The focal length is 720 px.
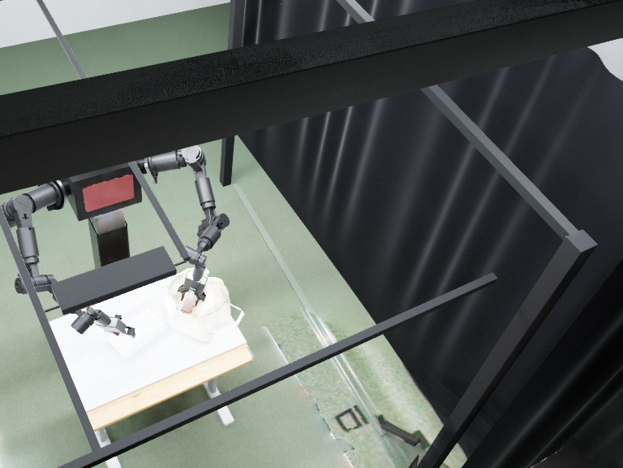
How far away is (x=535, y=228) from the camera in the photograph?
2852 millimetres

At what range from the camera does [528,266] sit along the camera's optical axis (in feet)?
9.757

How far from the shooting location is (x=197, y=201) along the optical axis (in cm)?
476.3

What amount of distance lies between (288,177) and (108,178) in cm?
167.7

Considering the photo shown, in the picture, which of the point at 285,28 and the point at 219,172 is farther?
the point at 219,172

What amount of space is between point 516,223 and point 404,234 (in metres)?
0.852

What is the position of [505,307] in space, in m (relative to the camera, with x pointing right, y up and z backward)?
(0.865, -0.327, -3.194)

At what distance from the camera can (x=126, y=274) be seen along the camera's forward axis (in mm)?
2316

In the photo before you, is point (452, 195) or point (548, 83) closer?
point (548, 83)

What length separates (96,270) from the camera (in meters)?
2.310

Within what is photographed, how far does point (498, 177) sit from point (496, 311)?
2.182 ft

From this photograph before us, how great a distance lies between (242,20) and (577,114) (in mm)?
2062

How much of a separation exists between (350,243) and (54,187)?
5.843 feet

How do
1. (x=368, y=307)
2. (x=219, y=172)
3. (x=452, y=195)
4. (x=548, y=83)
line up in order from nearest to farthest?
(x=548, y=83) < (x=452, y=195) < (x=368, y=307) < (x=219, y=172)

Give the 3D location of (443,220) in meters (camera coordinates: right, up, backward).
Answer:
(0.621, 0.063, -3.382)

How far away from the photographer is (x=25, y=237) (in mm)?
2975

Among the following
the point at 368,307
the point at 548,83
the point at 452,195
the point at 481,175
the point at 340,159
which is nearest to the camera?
the point at 548,83

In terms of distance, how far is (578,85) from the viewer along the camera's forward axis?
2.476 meters

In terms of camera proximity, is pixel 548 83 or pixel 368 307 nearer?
pixel 548 83

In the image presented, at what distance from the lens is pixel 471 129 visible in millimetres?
2502

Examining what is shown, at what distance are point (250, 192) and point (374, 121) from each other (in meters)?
1.468

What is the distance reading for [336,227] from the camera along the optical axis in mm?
4389

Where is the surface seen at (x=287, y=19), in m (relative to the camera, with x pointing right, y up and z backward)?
(-0.134, 1.201, -4.030)
